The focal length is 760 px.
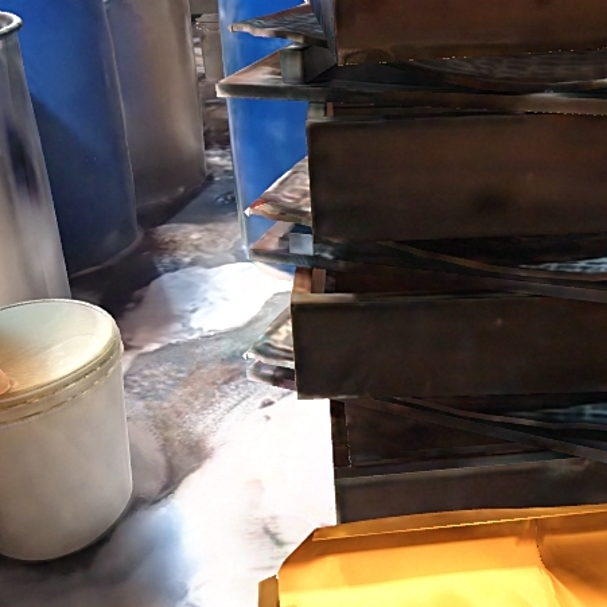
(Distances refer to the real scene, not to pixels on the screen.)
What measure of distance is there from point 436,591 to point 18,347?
108.6 cm

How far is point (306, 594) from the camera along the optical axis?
0.40 m

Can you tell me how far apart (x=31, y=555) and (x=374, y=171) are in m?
1.08

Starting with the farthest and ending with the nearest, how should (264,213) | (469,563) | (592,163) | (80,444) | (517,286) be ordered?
1. (80,444)
2. (264,213)
3. (517,286)
4. (592,163)
5. (469,563)

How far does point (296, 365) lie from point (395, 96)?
24.9 centimetres

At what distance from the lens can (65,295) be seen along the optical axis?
5.995 ft

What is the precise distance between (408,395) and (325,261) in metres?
0.14

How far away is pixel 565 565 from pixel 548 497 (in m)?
0.31

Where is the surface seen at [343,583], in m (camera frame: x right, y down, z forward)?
(0.022, 0.144, 0.401)

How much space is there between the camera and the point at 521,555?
0.40 meters

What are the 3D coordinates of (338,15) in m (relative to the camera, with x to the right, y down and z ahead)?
(0.025, -0.205, 0.528)

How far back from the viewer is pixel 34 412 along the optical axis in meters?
1.23

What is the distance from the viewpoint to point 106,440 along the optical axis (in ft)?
4.51

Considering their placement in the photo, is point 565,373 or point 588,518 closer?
point 588,518

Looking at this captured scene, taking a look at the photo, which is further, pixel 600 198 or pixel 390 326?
pixel 390 326

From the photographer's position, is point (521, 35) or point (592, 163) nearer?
point (521, 35)

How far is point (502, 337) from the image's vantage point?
2.130ft

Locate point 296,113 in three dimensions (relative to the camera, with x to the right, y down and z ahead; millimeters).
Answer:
(-17, -511, 2017)

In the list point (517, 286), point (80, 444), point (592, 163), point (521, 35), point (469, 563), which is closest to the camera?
point (469, 563)

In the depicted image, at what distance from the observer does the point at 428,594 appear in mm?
391

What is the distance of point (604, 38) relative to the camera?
21.44 inches

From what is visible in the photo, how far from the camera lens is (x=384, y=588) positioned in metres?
0.40

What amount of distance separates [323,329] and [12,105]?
1171mm
